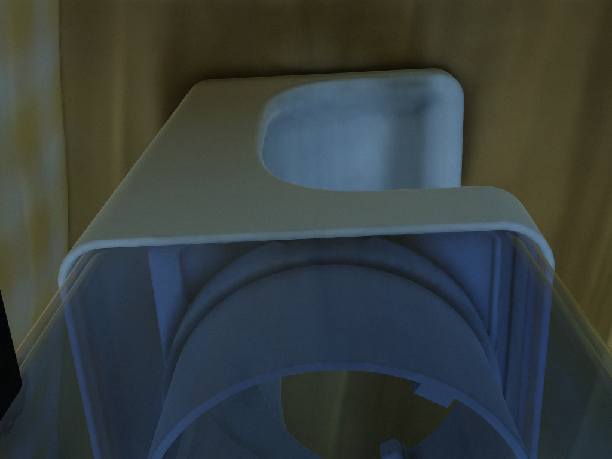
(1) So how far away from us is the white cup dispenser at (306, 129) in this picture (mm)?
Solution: 331
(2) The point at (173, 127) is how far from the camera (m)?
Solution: 0.253
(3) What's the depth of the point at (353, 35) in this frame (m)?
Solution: 0.327
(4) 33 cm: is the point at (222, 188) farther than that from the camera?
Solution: no
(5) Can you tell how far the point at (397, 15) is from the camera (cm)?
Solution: 32.4
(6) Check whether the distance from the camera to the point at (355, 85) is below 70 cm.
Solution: yes
